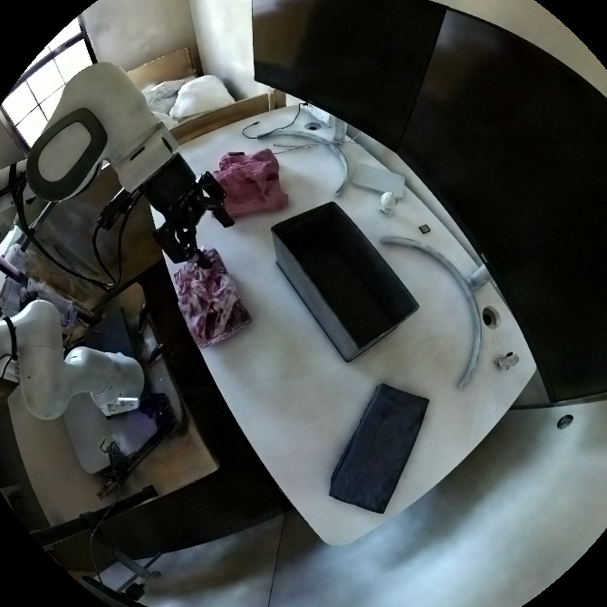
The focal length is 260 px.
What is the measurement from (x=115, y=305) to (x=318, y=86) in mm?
962

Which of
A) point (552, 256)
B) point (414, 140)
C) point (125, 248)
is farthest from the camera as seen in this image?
point (125, 248)

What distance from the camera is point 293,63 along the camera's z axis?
48.5cm

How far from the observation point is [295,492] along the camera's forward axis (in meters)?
0.419

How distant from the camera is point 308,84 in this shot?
51.3cm

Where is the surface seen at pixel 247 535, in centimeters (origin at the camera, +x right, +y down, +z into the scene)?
(-32.1, 125.6, 95.4)

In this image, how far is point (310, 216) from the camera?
1.676 ft

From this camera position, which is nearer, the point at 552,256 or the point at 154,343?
the point at 552,256

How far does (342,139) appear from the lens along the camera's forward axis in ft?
2.454

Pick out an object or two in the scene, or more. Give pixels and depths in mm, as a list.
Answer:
- flat white slab [391,184]: 686 mm
- dark folded cloth [385,435]: 430 mm
- open box [344,288]: 571 mm
- monitor [601,255]: 156 mm

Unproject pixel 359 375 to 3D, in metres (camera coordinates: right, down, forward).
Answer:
(0.114, 0.150, 0.505)

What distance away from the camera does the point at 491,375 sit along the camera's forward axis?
49.1cm

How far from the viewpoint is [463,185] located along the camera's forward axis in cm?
35.6

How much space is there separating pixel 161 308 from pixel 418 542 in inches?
70.45

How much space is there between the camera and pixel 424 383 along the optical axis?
0.494 metres

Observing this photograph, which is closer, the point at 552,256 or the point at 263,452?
the point at 552,256

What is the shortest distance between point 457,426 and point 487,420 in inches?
3.75

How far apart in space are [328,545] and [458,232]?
114.4cm
